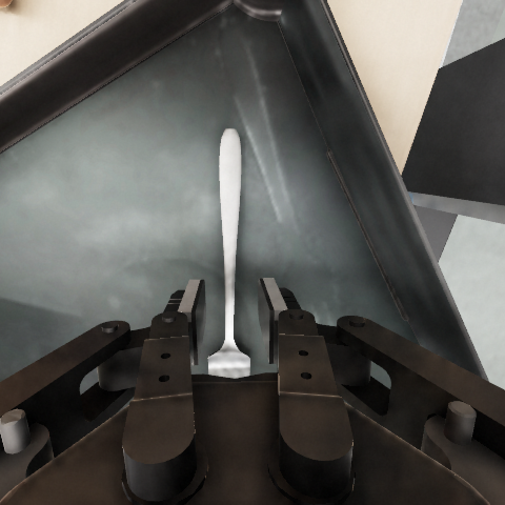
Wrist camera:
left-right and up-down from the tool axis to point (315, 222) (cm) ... 4 to the right and 3 up
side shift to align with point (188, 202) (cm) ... 2 to the left
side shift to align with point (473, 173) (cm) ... 20 to the right
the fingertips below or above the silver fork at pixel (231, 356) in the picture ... above
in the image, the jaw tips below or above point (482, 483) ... above
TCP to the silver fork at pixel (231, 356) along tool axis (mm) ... 27
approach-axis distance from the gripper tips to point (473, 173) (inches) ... 6
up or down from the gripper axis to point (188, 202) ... up
